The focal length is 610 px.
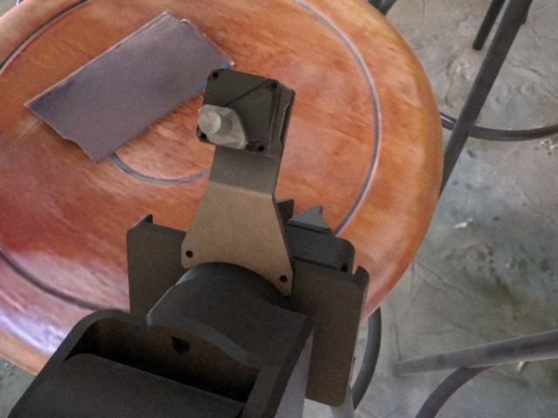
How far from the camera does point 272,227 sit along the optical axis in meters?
0.225

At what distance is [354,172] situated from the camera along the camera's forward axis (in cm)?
35.6

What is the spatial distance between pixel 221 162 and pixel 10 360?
0.181 meters

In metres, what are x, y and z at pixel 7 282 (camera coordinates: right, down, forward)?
(-0.147, 0.040, 0.328)

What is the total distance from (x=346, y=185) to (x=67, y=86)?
191 millimetres

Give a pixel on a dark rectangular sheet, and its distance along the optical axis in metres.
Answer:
(105, 115), 0.379 metres

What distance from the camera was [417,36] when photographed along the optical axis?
1400 mm

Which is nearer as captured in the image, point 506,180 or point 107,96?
point 107,96

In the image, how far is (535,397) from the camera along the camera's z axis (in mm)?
1048

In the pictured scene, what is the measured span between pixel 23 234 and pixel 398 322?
86.6cm

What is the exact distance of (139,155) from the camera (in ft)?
1.224

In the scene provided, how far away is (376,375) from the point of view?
106.3 cm

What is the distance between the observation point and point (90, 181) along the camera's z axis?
0.363 m

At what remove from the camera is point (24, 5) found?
42.9cm

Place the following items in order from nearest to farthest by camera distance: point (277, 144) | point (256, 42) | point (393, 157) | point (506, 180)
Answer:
point (277, 144), point (393, 157), point (256, 42), point (506, 180)

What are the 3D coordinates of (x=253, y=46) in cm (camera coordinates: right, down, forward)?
(-1.7, -11.0, 40.9)

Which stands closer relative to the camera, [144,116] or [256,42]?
[144,116]

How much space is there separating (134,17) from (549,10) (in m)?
1.299
